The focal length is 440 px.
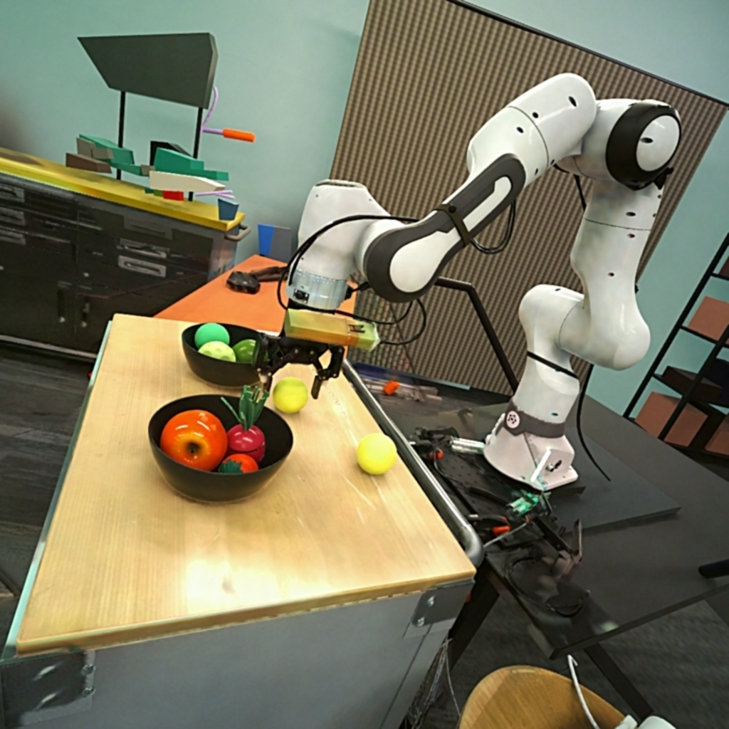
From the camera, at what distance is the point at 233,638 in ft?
1.376

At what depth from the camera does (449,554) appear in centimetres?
54.1

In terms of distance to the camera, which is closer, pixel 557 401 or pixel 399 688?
pixel 399 688

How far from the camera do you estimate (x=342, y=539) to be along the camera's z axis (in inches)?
20.29

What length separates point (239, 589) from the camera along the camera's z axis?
422 mm

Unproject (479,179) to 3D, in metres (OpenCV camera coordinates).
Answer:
(0.149, -0.240, 0.563)

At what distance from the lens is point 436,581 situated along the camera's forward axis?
1.652ft

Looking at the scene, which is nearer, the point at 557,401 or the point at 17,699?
the point at 17,699

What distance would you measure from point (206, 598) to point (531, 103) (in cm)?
71.4

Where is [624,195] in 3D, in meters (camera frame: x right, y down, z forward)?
(0.417, -0.271, 0.699)

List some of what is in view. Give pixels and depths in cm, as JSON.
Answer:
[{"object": "red radish toy", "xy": [250, 435], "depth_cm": 55.1}, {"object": "yellow ball", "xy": [369, 454], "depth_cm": 61.9}]

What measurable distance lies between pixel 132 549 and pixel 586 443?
1.204m

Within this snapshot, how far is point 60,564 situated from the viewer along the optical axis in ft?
1.298

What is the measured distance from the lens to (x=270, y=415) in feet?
1.988

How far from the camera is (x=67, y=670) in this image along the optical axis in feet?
1.178

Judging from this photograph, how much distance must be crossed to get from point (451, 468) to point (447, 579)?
469 millimetres

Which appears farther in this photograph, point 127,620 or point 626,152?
point 626,152

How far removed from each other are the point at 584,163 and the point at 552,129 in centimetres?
11.1
